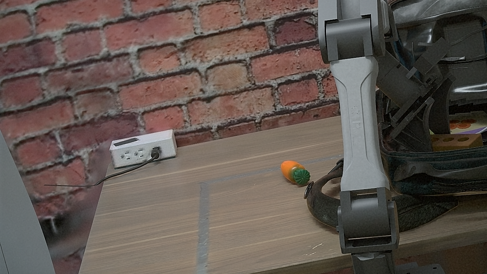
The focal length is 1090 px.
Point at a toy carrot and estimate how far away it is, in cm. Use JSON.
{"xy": [292, 173], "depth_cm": 205.6}
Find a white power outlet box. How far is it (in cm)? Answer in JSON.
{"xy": [135, 153], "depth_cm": 235.3}
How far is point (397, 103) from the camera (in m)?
1.852
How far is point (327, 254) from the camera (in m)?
1.739
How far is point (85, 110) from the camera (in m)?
2.391
